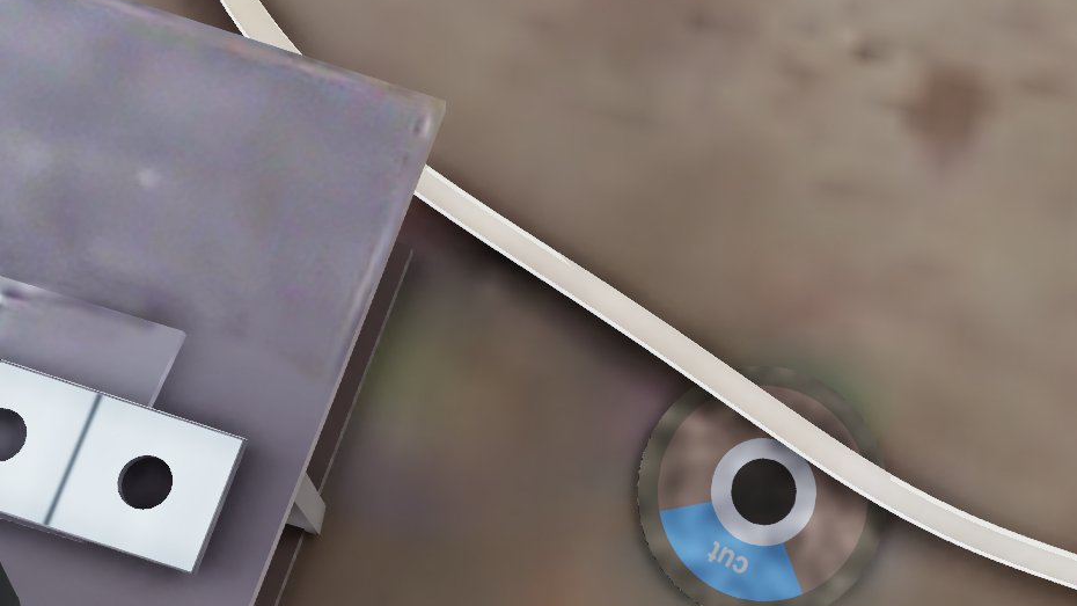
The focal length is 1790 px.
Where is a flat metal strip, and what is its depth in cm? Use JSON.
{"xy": [82, 442], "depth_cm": 38.3}
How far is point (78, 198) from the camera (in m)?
0.407
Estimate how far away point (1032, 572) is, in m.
0.503
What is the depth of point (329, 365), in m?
0.404
